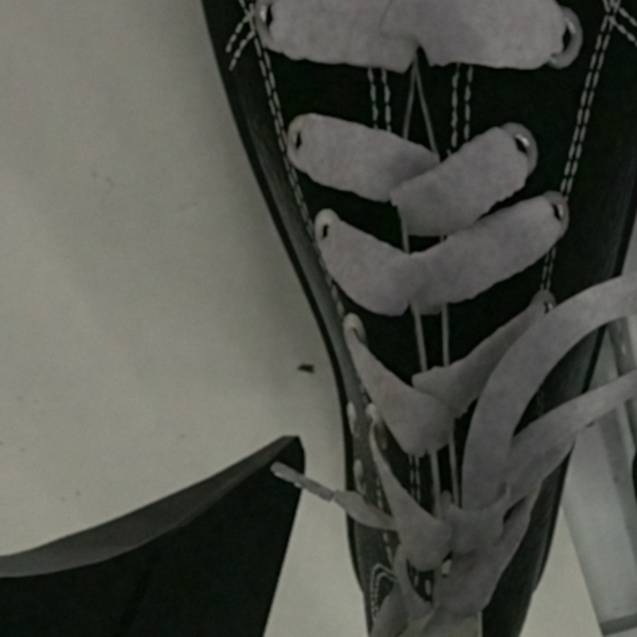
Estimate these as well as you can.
From this vantage point, how far off is point (x=320, y=47)? Relative to the camera, point (x=320, y=47) sits at a depth of 0.092 m.
I want to know how far the black shoe at (x=466, y=539) is from the camera. The picture puts the black shoe at (x=466, y=539) at a depth of 0.080 m.
Guess how far point (x=355, y=34) is from the lens. In camera coordinates, point (x=355, y=34) has a depth of 0.089 m.
Hey, which is nearer the camera, point (x=239, y=332) or point (x=281, y=10)? Of point (x=239, y=332) and point (x=281, y=10), the one in front from the camera's view is point (x=281, y=10).
what is distance of point (x=407, y=532) to the camera The z-distance from the camera to point (x=407, y=532) is 0.085 m.
Quick one: point (x=394, y=593) nearer the lens than point (x=419, y=546)? no
What's the length of the vector from point (x=394, y=593) to the black shoe at (x=466, y=539)? Measured in 3D, the distance from point (x=394, y=593) to the black shoe at (x=466, y=539) is 0.033 m.
